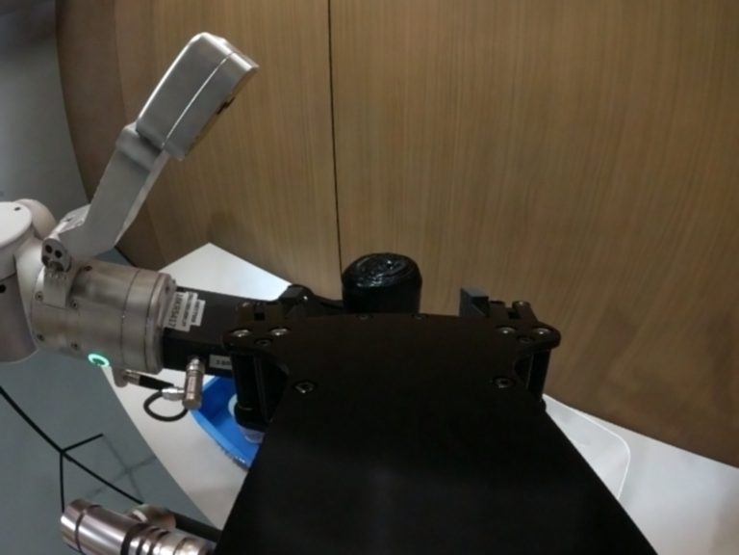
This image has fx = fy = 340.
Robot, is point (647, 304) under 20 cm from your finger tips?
No

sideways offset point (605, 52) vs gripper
Right: 26.5 cm

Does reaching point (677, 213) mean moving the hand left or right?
Right

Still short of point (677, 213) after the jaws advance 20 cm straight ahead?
No

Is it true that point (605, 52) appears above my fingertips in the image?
Yes

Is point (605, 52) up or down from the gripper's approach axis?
Up

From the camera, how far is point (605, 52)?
25.5 cm

